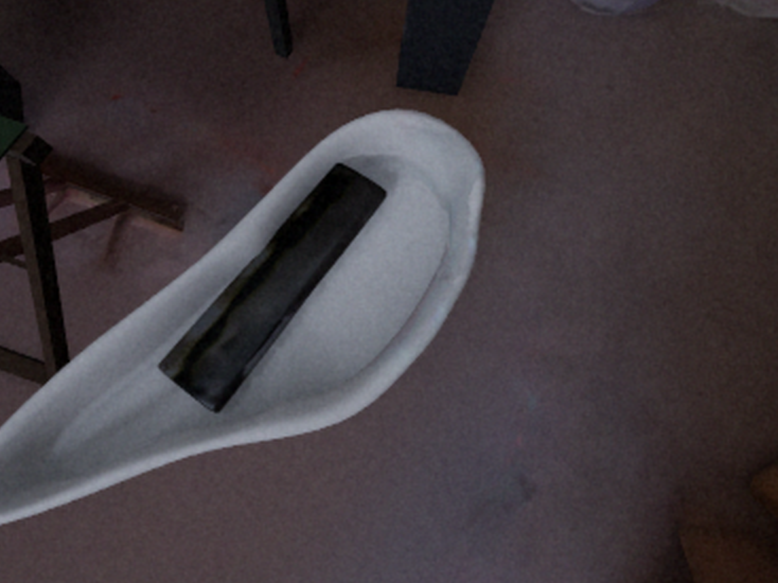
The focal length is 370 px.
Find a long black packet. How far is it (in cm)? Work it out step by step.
Position in the image: (316, 238)
Endpoints: (186, 391), (357, 171)
Apparent span = √((357 − 186)² + (391 − 171)²) = 279 px
True span ≈ 32.3 cm
Depth = focal length × true span / apparent span = 370 × 32.3 / 279 = 42.8 cm
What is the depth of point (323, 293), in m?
0.47
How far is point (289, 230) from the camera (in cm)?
46.3
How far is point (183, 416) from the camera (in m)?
0.41
